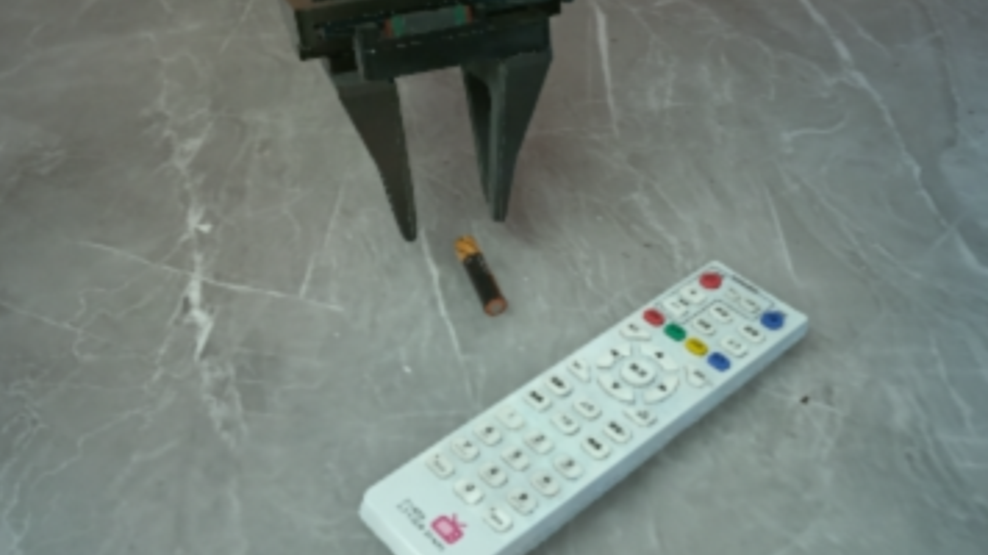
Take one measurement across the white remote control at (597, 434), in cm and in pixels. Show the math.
Actual size ≈ 5.0 cm
Endpoints: (547, 369), (628, 474)
Size in the image = √((628 − 547)² + (474 − 369)²) = 133 px
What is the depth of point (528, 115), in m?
0.381
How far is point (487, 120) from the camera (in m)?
0.417
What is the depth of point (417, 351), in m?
0.403
